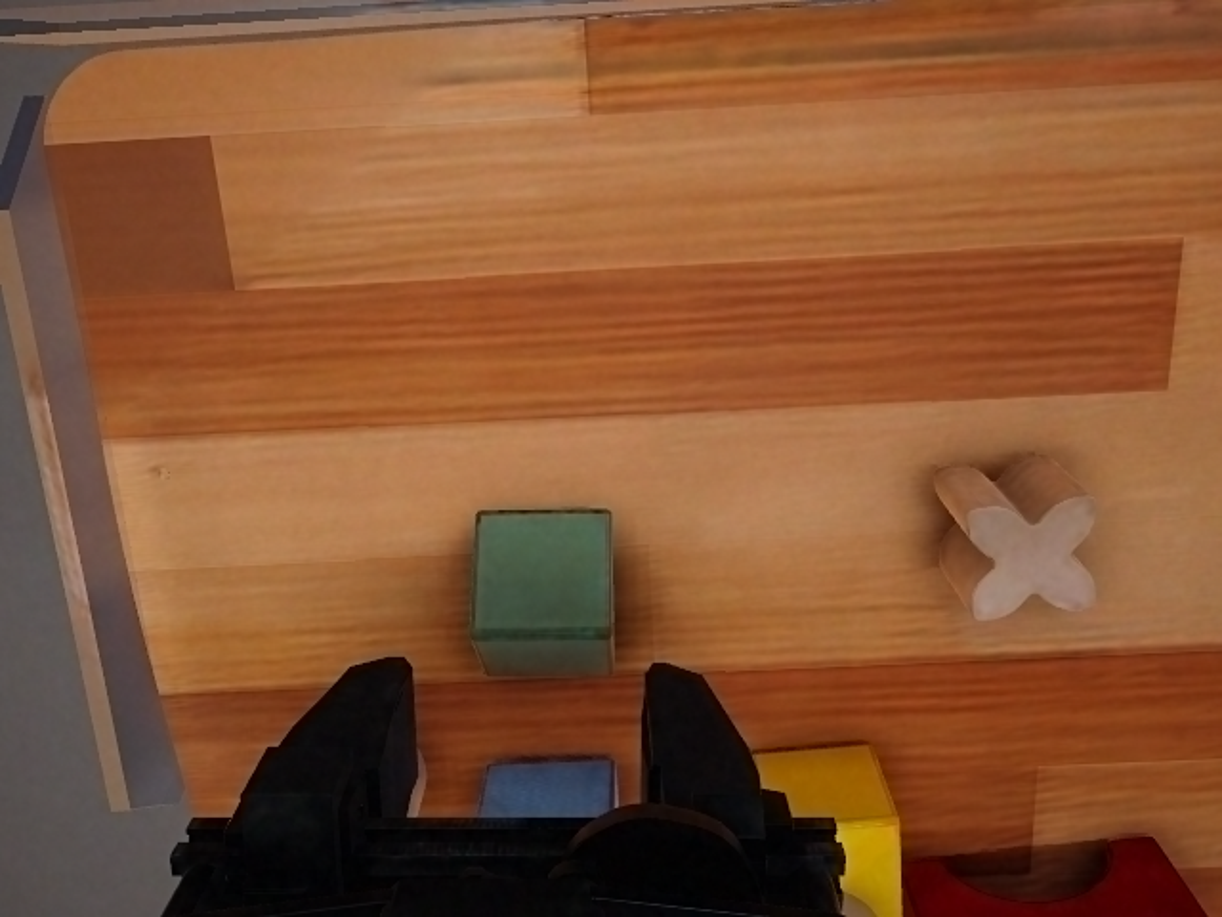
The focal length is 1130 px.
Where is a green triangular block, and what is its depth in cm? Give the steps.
Location: (539, 600)
Edges: (472, 592), (612, 592)
Apparent size = 612 - 472 = 140 px
True size: about 2.9 cm
Distance from the camera = focal length * true size / apparent size = 1130 * 2.9 / 140 = 23.4 cm
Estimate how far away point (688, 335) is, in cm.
23.2
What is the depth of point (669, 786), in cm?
16.9
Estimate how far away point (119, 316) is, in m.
0.232
